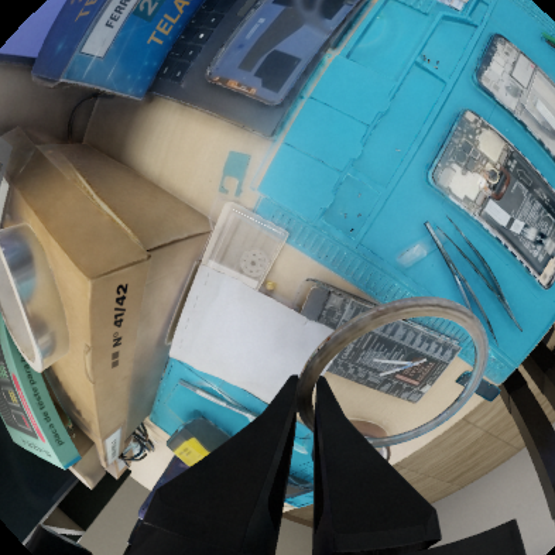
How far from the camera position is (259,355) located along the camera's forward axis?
0.219 m

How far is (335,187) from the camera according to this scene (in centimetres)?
17.2

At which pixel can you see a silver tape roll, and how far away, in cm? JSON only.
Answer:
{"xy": [7, 250], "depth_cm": 8.1}

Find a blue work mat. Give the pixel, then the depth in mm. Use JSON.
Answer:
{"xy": [363, 139], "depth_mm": 155}

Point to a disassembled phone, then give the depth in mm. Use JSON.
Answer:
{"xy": [547, 228], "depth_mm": 123}

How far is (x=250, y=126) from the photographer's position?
0.170 meters

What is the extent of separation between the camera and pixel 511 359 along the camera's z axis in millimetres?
168

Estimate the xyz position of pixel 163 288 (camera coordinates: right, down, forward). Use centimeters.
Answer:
(-8.9, 0.8, 18.6)

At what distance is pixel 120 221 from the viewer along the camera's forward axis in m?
0.140

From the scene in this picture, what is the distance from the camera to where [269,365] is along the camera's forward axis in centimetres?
22.0

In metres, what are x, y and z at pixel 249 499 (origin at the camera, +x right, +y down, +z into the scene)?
(-0.006, 0.040, 0.034)

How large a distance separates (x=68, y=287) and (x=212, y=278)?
119mm

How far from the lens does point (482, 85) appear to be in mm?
110

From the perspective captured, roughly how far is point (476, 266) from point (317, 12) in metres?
0.240

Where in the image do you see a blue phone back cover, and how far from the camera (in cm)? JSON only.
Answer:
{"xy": [284, 37], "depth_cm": 13.6}

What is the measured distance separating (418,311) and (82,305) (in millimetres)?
146

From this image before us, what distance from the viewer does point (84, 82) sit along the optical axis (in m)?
0.115

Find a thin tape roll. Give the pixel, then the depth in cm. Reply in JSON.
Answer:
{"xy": [341, 342], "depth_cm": 8.4}

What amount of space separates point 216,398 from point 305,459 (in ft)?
0.492

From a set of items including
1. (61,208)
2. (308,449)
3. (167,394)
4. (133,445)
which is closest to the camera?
(61,208)

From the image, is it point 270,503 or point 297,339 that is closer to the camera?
point 270,503

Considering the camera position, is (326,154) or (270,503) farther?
(326,154)
